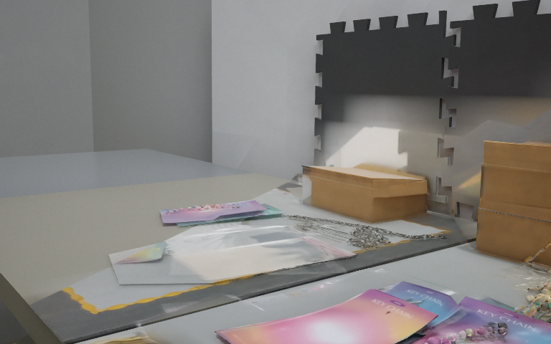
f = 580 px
Prompt: I'm trying to tell which is farther from the camera, pixel (204, 127) or pixel (303, 168).
Response: Pixel (204, 127).

Prompt: I'm trying to tell which is farther from the camera, pixel (214, 331) or the mailing box @ (346, 197).
Response: The mailing box @ (346, 197).

Prompt: I'm trying to tell which is farther from the camera, pixel (107, 54) or pixel (251, 264).
Response: Pixel (107, 54).

Prompt: I'm trying to tell which is farther from the camera, pixel (218, 240) or pixel (55, 168).
Response: Pixel (55, 168).

